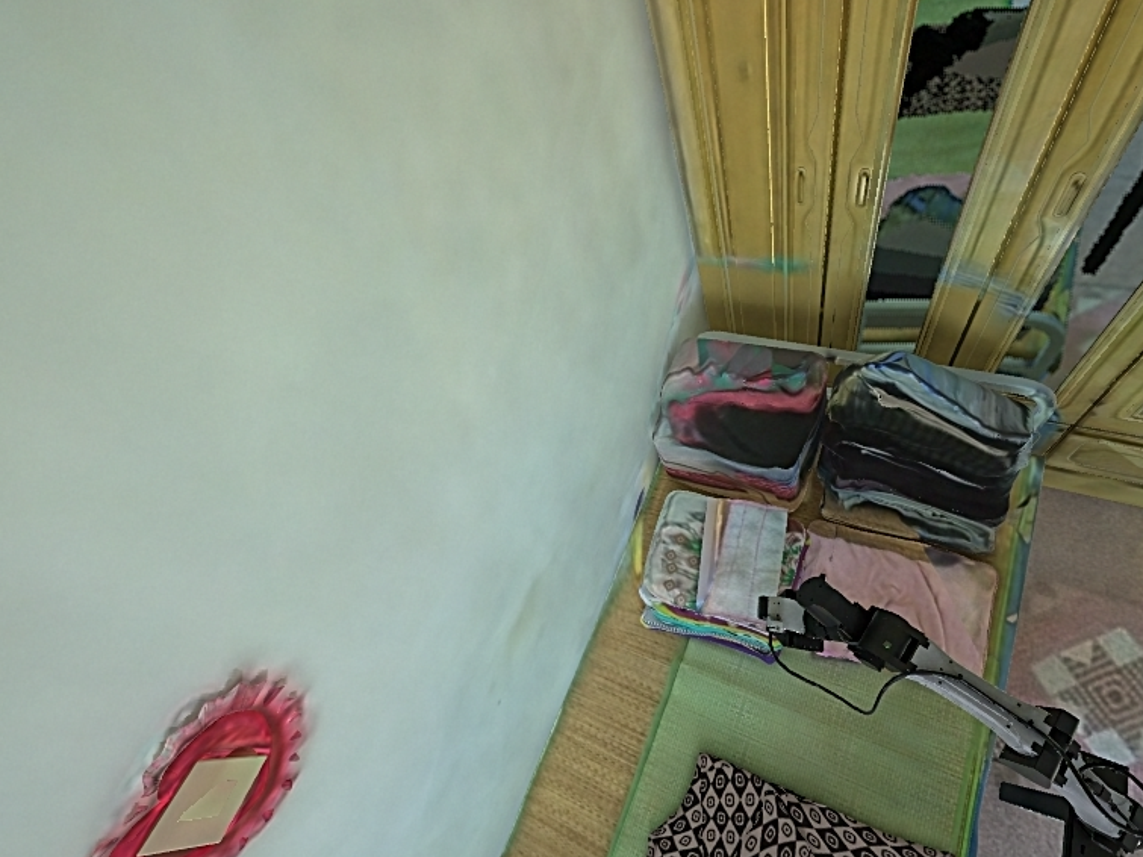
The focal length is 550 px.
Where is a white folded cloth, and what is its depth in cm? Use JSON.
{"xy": [736, 527], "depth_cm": 119.6}
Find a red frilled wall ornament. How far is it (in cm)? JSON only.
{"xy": [191, 815], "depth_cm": 53.6}
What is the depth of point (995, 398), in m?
1.071
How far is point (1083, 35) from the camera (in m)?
0.700
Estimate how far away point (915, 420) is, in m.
1.113
